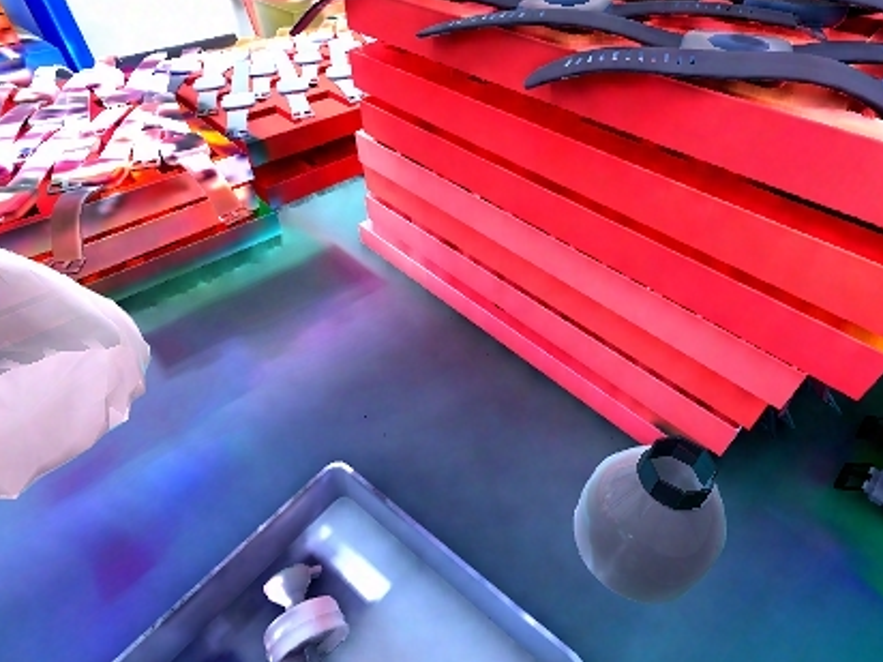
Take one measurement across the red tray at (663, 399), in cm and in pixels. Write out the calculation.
True span: about 33.4 cm
Opposite edges: (364, 197), (731, 441)
Span in pixels = sqrt((731 - 364)^2 + (441 - 197)^2) = 441 px
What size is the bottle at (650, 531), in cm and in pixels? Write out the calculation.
True span: about 7.8 cm
Opposite edges: (639, 445), (660, 604)
Span in pixels = sqrt((660 - 639)^2 + (604 - 445)^2) = 160 px
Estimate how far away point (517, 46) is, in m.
0.226
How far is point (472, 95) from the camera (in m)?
0.277
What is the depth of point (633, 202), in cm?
22.8
